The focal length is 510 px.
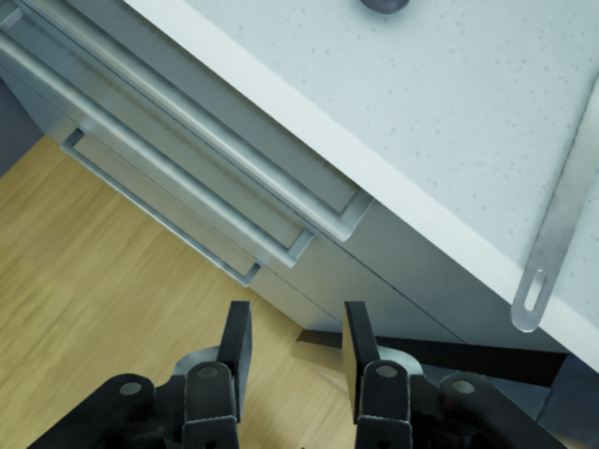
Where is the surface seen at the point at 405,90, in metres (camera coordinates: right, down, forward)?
(0.051, -0.065, 0.247)

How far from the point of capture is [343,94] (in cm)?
23.9

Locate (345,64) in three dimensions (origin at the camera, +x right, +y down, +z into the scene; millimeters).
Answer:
(22, -76, 242)

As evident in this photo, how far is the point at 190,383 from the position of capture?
0.130 metres

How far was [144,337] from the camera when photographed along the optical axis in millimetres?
1044

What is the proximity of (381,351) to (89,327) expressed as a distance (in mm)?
994

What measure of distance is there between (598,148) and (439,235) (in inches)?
3.66

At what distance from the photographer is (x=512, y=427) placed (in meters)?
0.115

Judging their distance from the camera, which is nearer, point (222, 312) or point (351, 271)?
point (351, 271)

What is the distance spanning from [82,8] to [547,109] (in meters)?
0.306

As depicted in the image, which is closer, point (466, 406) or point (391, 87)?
point (466, 406)

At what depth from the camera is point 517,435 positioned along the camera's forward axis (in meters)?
0.113

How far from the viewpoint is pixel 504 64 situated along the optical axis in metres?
0.262

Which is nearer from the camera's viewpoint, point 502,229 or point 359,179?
point 502,229

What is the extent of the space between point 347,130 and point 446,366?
0.325m

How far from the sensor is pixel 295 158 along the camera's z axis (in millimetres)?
344

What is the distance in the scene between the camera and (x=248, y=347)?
0.169 m

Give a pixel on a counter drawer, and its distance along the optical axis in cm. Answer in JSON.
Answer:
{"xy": [213, 241], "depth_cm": 83.9}
